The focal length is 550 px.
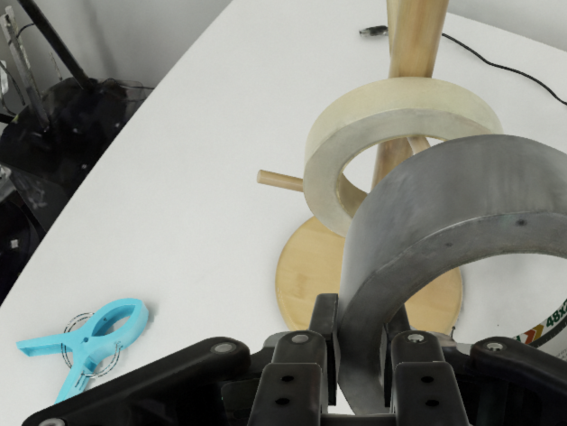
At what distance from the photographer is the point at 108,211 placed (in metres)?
0.538

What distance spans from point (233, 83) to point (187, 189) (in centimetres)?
15.6

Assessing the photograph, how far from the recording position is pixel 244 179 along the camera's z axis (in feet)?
1.810

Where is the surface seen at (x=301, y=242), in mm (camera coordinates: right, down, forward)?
(16, 26, 490)

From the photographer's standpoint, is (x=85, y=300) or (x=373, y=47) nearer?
(x=85, y=300)

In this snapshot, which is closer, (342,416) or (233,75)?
(342,416)

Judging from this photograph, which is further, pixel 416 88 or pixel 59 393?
pixel 59 393

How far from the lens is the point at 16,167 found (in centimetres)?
98.5

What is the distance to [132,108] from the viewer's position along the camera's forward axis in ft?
3.450

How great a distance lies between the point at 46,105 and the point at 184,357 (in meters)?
1.089

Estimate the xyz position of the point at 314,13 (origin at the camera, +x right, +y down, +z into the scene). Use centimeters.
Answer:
(3.6, -26.4, 70.5)

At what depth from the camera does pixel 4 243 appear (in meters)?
1.306

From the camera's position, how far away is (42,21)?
903 millimetres

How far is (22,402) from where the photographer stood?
43.1 cm

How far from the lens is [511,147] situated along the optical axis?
0.505 feet

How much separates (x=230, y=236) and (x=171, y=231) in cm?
5.7

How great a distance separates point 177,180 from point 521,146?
43.9 centimetres
